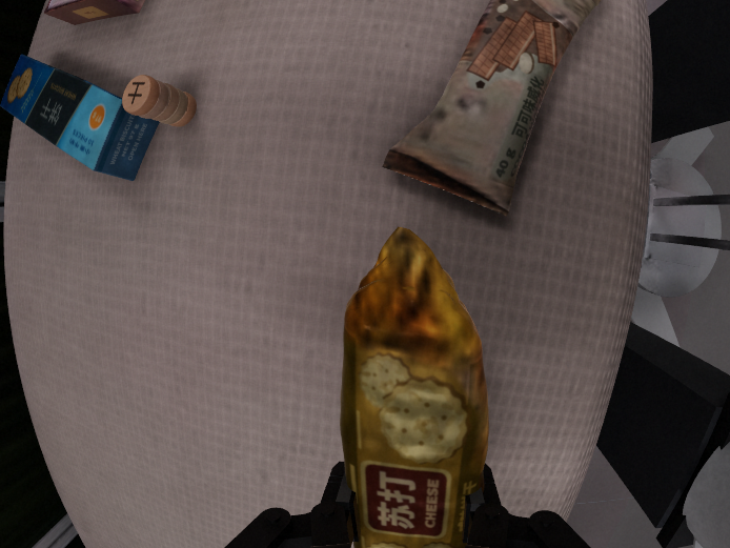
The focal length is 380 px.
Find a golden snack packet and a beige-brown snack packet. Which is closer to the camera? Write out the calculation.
Golden snack packet: at (408, 533), depth ~ 12.8 cm
Beige-brown snack packet: at (487, 138), depth ~ 18.8 cm
Depths: 12.8 < 18.8
Closer to the camera: golden snack packet
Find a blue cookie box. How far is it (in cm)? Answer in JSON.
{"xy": [87, 115], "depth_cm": 15.5}
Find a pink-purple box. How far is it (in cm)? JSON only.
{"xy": [125, 0], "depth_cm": 15.6}
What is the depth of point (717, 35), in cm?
24.1
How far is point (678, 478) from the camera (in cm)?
27.4
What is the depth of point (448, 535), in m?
0.129
